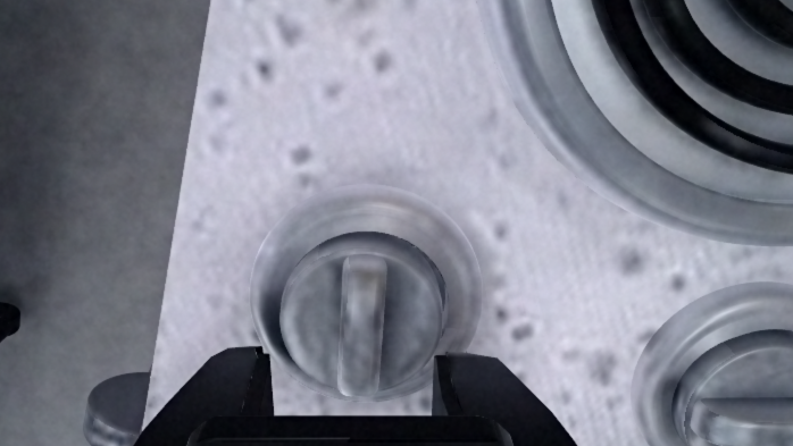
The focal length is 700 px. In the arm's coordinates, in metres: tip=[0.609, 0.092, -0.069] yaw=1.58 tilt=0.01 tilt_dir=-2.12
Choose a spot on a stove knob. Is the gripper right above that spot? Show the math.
Stove knob: at (336, 331)
Where the gripper would land: (354, 359)
Offset right in the picture ≈ -0.004 m
Offset up in the picture ≈ 0.001 m
Picture right, in the arm's axes = (cos(yaw), sin(yaw)) = (cos(1.58), sin(1.58)) = (-0.009, 1.000)
Picture up, in the arm's axes = (-sin(yaw), cos(yaw)) = (-1.000, -0.009)
Move = offset right · picture right + offset up · picture up = -0.004 · (-0.009, 1.000) + 0.001 · (-1.000, -0.009) = (-0.001, -0.004) m
Goal = tip + move = (0.609, 0.092) + (-0.001, -0.004) = (0.608, 0.088) m
Length of the move = √((-0.001)² + (-0.004)²) = 0.004 m
Lined up (within 0.02 m)? 0.004 < 0.02, so yes
